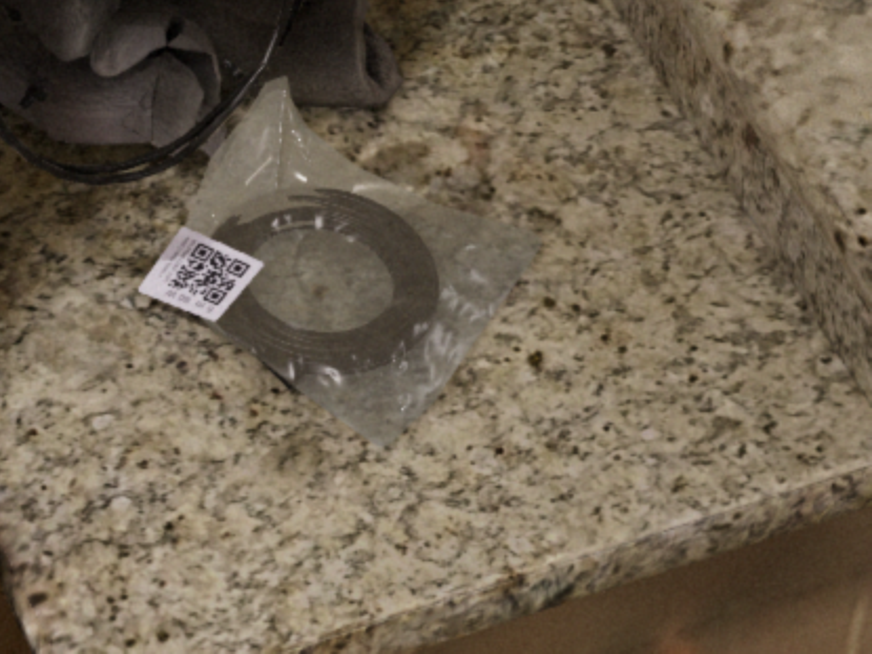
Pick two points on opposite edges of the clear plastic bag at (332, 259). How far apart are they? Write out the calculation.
Real size ≈ 17.9 cm
Endpoints: (203, 175), (470, 348)
Size in pixels = sqrt((470 - 203)^2 + (348 - 175)^2) = 318 px
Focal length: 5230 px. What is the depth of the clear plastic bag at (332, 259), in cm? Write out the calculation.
Distance from the camera = focal length * real size / size in pixels = 5230 * 17.9 / 318 = 294.4 cm
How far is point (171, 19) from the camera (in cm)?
290.5
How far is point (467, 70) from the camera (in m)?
2.995
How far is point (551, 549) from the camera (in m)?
2.764
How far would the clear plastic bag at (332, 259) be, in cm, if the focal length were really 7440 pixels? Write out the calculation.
Distance from the camera = focal length * real size / size in pixels = 7440 * 17.9 / 318 = 418.8 cm
